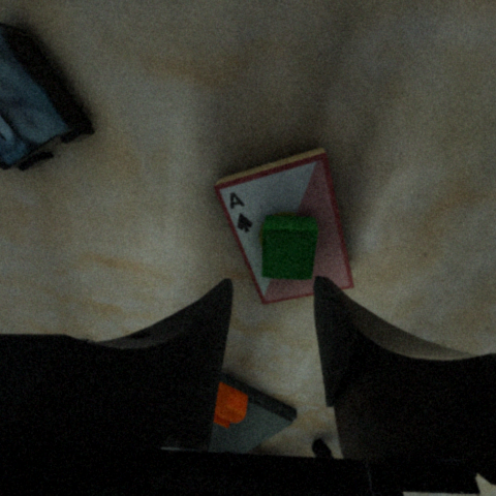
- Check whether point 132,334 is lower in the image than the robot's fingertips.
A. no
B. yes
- B.
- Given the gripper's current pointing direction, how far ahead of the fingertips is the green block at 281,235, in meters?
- 0.015 m
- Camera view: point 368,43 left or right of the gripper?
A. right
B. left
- A.
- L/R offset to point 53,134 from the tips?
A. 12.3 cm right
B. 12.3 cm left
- B.
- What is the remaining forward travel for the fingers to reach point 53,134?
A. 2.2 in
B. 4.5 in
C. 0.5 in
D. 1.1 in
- A.
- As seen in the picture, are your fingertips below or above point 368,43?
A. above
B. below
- B.
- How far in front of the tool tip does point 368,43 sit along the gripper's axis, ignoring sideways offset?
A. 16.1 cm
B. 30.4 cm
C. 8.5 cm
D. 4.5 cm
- C.
